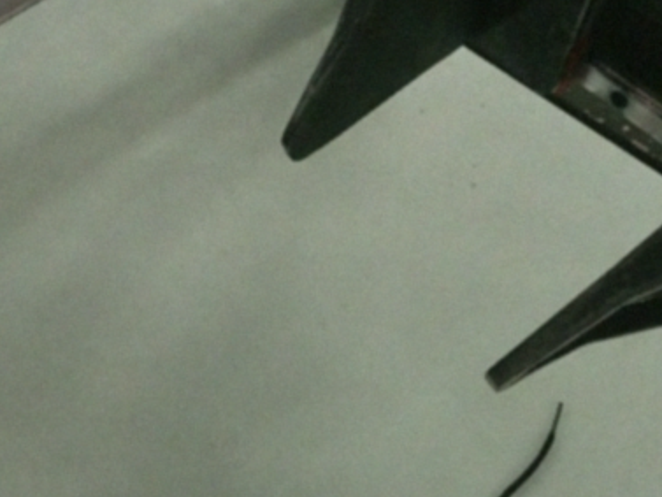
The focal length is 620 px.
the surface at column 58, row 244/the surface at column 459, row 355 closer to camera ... the surface at column 459, row 355
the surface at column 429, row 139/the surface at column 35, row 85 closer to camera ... the surface at column 429, row 139
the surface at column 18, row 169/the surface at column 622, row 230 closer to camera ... the surface at column 622, row 230
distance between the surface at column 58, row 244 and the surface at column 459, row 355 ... 308 millimeters
